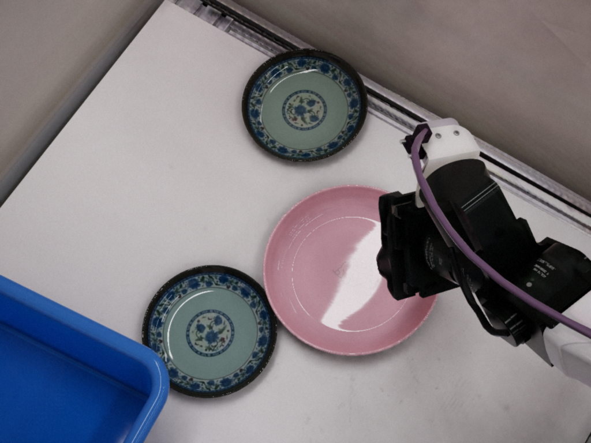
[request] Can you tell how far the spot at column 240, row 48 is from the camera?
[reply] 125.8 centimeters.
[request] What's the distance to the green patterned plate at column 299, row 117 from the camera position?
[reply] 121.4 centimeters.
[request] Say the depth of the spot at column 397, row 33.
[reply] 114.1 centimeters.
[request] camera to the spot at column 420, row 313 distance pls
[reply] 110.7 centimeters.
[request] I'd like the distance from the camera to the spot at column 21, row 327.
[reply] 112.1 centimeters.
[request] I need to know if the spot at column 350, row 8 is closer than 170 centimeters to the camera. True or false?
[reply] True.
[request] Depth estimate for the spot at column 114, row 301, please.
[reply] 115.3 centimeters.
